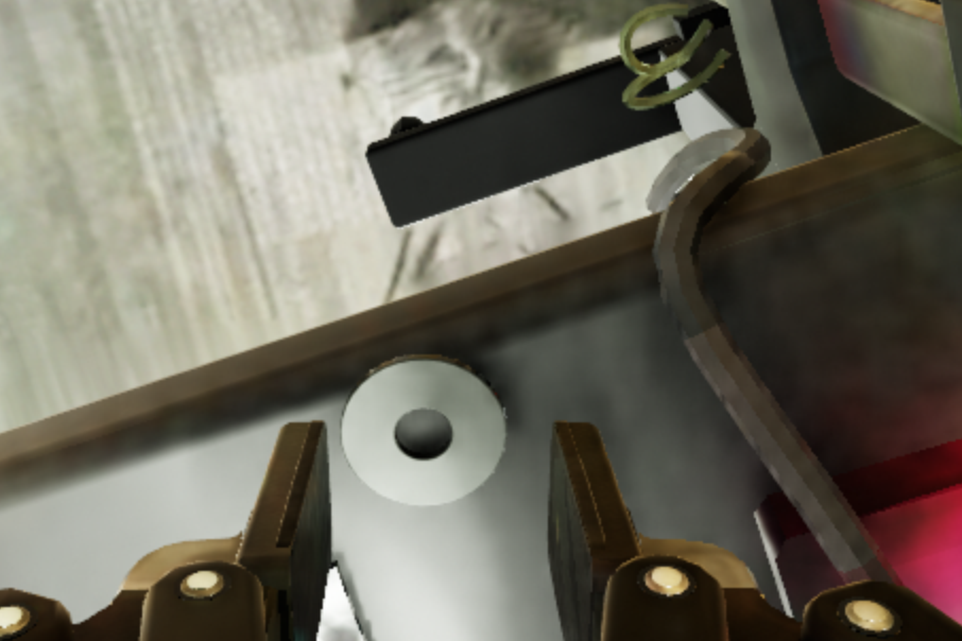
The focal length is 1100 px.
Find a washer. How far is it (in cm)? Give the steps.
Position in the image: (413, 478)
Edge pixels: (340, 429), (507, 429)
Apparent span = 507 - 340 = 167 px
Actual span ≈ 2.5 cm
Distance from the camera = focal length · actual span / apparent span = 1100 · 2.5 / 167 = 16.5 cm
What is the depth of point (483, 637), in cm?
17.7
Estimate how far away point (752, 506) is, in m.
0.170
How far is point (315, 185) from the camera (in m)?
0.974
